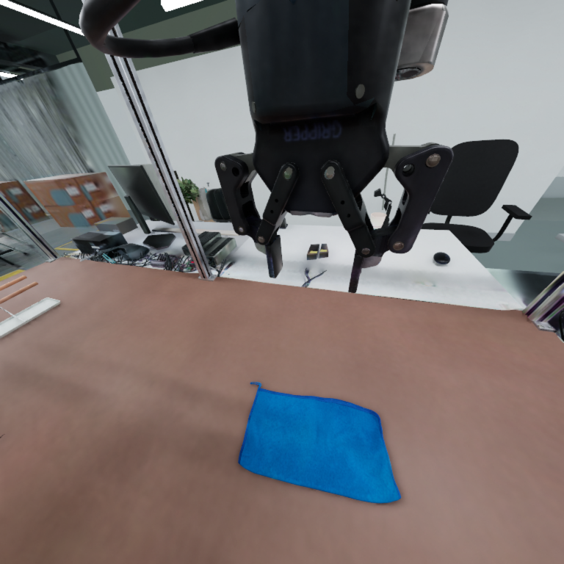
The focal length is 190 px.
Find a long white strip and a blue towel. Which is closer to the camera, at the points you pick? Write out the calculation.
Long white strip: pixel (18, 319), depth ~ 76.5 cm
Blue towel: pixel (344, 455), depth ~ 37.3 cm
Depths: 37.3 < 76.5
Answer: blue towel
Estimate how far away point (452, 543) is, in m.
0.288
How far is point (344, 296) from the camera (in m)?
0.731
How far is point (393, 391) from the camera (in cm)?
45.8
